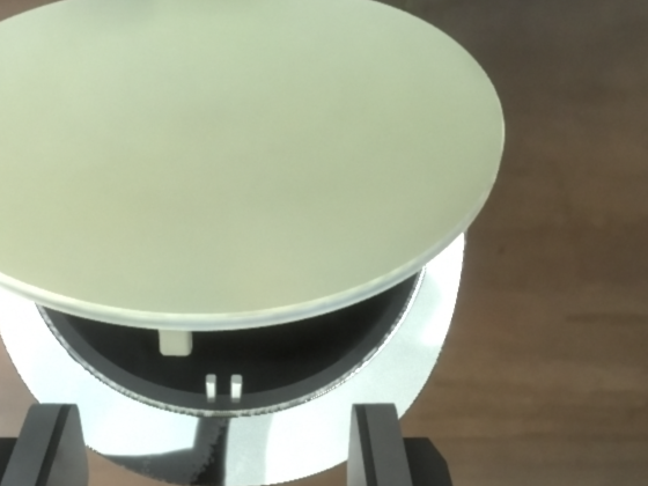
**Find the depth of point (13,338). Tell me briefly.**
200mm or so.

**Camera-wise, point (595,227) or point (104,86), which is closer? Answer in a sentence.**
Pretty sure it's point (104,86).

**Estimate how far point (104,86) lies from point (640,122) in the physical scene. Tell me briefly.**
Estimated: 284mm.

